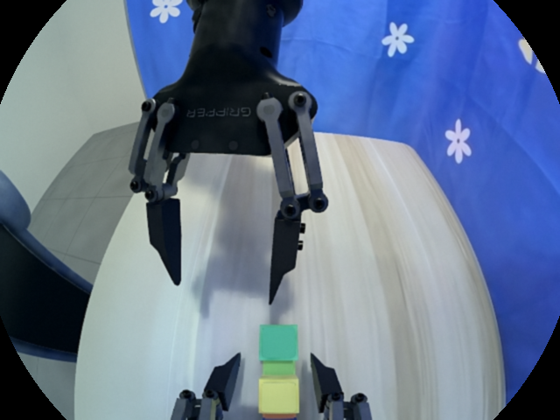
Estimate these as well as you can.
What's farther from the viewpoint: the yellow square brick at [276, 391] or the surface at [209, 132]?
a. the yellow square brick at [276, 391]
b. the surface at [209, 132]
a

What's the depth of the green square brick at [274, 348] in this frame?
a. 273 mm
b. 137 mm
b

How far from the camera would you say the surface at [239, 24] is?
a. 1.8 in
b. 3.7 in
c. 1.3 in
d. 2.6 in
d

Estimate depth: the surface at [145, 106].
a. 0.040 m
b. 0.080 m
b

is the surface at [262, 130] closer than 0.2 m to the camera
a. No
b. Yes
b

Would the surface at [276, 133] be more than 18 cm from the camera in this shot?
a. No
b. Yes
a

